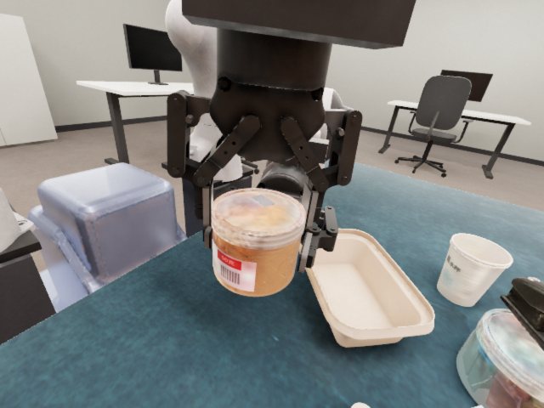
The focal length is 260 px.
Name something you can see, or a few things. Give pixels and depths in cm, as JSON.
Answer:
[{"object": "white cup", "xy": [474, 261], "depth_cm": 34.0}, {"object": "beige food container", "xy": [359, 297], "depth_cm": 37.5}, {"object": "clear round tub", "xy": [254, 281], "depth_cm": 21.1}]

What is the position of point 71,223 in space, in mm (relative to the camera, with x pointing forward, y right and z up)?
(480, -375, -37)

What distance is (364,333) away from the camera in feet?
0.838

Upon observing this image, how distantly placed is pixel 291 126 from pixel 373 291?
0.304 m

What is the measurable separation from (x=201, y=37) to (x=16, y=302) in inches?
21.14

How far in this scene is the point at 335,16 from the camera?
3.98 inches

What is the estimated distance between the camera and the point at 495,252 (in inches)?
14.71

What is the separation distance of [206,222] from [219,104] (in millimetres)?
94

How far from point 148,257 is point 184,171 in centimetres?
49.1

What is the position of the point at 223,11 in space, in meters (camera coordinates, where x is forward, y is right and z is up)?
(0.096, -0.018, 0.072)

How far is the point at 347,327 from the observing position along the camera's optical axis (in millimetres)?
257

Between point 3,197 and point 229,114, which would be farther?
point 3,197

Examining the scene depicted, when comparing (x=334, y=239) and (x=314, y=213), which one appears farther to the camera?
(x=334, y=239)

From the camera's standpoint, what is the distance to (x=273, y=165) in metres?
0.369

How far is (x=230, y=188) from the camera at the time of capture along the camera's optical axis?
0.326m

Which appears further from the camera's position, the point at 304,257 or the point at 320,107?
the point at 304,257

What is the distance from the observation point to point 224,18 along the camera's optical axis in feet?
0.318

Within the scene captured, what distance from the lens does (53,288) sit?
29.91 inches
